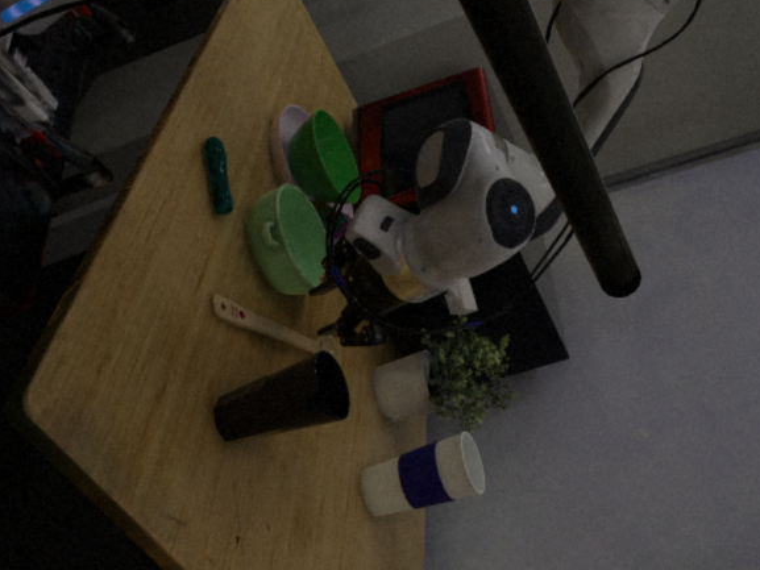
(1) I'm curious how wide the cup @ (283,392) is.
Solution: 6.4 cm.
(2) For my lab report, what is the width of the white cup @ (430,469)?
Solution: 8.1 cm.
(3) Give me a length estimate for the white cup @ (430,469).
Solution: 17.6 cm.
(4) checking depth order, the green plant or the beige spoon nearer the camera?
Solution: The beige spoon.
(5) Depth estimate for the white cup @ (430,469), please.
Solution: 122.1 cm.
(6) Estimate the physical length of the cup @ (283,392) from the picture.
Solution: 14.3 cm.
